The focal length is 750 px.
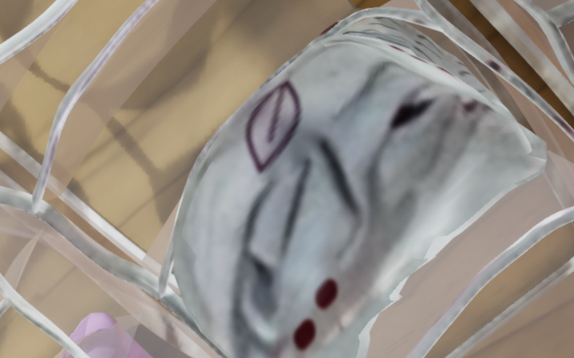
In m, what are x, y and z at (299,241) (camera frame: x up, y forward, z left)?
(-0.011, 0.137, -0.002)

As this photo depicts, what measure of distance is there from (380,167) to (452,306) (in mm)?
53

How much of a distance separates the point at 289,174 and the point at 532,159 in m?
0.045

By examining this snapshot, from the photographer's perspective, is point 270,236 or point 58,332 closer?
point 270,236

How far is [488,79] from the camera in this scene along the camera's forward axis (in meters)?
0.223

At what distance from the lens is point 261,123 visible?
13.4 centimetres

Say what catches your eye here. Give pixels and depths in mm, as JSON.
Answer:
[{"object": "white printed garment", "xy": [300, 271], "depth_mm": 141}]

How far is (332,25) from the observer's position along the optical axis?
0.632ft

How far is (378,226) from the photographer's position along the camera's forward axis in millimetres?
138

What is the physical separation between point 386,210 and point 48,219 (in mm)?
65

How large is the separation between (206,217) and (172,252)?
0.017 meters

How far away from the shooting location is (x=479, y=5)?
21.3cm

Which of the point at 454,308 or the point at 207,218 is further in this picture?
the point at 454,308

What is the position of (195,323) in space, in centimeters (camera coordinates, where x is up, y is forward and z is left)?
(-3.1, 15.8, 2.0)

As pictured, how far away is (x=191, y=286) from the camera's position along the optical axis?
14.4 cm

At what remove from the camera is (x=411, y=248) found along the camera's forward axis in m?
0.141

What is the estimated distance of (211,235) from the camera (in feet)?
0.454
